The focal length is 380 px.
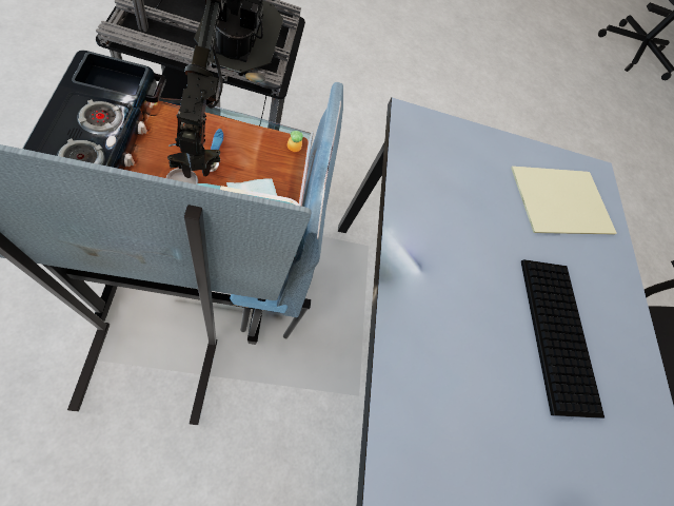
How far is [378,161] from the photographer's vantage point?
4.144 ft

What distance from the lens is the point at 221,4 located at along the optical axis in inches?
25.99

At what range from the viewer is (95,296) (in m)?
1.198

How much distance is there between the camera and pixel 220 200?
1.742 ft

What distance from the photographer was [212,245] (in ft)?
2.176

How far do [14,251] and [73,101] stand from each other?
13.49 inches

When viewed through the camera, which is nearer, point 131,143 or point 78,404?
point 131,143

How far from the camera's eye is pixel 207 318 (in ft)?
3.398

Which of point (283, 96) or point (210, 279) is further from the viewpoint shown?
point (283, 96)

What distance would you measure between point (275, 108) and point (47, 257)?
69.0cm

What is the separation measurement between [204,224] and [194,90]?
0.242 metres

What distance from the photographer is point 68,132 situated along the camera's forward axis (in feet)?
2.584

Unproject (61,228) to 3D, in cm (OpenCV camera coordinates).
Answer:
(-47.6, -4.2, 64.9)

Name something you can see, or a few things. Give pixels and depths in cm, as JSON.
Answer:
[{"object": "black computer keyboard", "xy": [572, 351], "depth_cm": 88.1}]

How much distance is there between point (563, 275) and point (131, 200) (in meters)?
0.973

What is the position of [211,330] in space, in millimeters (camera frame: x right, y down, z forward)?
(-385, 237, 1159)

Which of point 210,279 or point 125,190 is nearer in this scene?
point 125,190

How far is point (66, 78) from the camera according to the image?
83.5 centimetres
